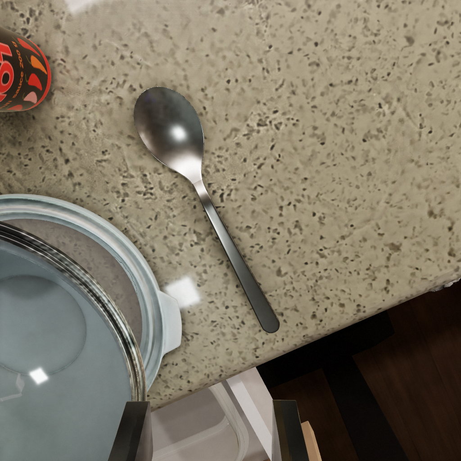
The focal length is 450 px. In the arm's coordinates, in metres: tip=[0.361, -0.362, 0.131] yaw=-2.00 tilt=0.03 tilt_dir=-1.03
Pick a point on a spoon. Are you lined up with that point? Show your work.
Spoon: at (178, 137)
Spot straight below the gripper: (218, 255)
Offset right in the image ≈ -0.025 m
Offset up in the image ≈ 0.082 m
Image right, in the arm's axes = (cos(yaw), sin(yaw)) = (cos(-2.00), sin(-2.00)) = (-0.416, -0.909)
Image up, in the arm's axes = (-sin(yaw), cos(yaw)) = (0.909, -0.416)
Move = offset right × image right + offset up × image up = -0.025 × (-0.416, -0.909) + 0.082 × (0.909, -0.416) = (0.085, -0.011) m
Goal = tip + move = (0.361, -0.362) + (0.085, -0.011) = (0.446, -0.373) m
Length of the move = √(0.085² + (-0.011)²) = 0.086 m
Lined up (within 0.02 m)? 0.086 ≥ 0.02, so no
